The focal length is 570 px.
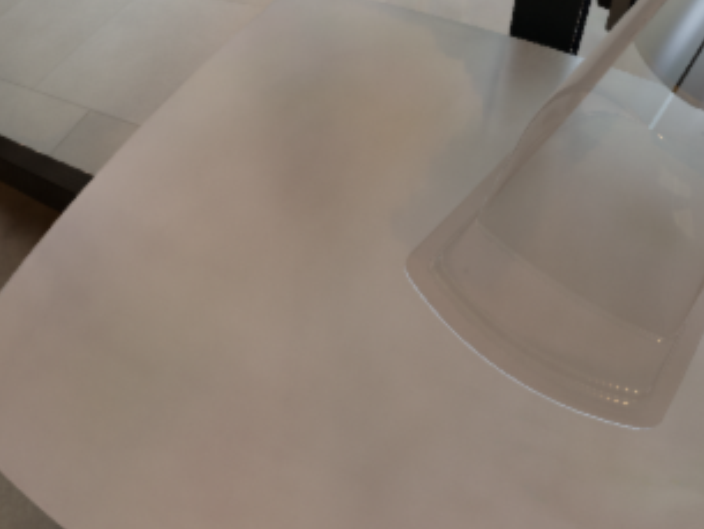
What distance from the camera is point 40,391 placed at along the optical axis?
0.822 feet

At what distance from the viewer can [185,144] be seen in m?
0.33

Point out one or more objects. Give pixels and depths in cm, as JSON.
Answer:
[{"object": "clear container", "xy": [596, 313], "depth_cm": 10.4}]

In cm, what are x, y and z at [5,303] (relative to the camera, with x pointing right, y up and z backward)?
(-19.4, -2.7, -27.8)

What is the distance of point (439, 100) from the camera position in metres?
0.34

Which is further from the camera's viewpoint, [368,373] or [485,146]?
[485,146]

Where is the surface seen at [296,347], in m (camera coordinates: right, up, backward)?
(-0.026, -0.038, -0.257)

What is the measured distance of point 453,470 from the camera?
222 millimetres

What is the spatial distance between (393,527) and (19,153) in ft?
4.38

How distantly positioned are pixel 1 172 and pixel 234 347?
1366 mm

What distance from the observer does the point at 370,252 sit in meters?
0.28

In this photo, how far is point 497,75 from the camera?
349 millimetres

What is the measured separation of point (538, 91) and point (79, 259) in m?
0.30

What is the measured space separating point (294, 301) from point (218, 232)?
0.06 m

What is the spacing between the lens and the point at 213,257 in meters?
0.29

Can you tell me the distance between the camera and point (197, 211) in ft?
0.99

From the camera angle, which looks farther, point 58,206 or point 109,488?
point 58,206

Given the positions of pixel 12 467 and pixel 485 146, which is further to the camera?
pixel 485 146
